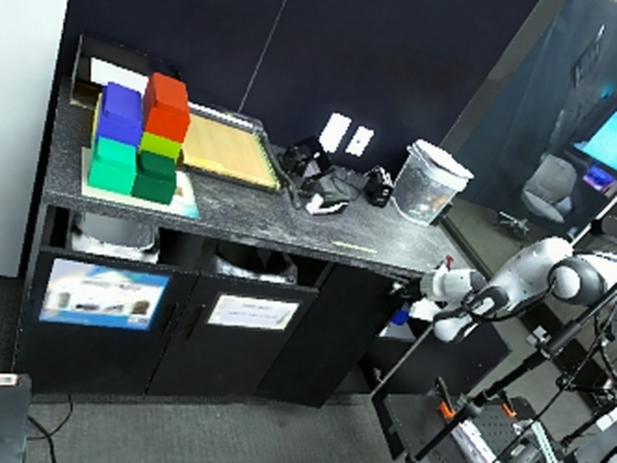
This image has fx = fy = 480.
From where the picture was taken, the paper cutter seen at (244, 155) is about 1.57 metres away.
From where the picture was taken, pixel (301, 428) is about 1.94 metres away.
From where the picture was taken, the clear plastic tub seen at (430, 173) is about 1.81 metres away.
From where the picture was taken, the blue toy brick seen at (119, 123) is about 1.18 metres away.
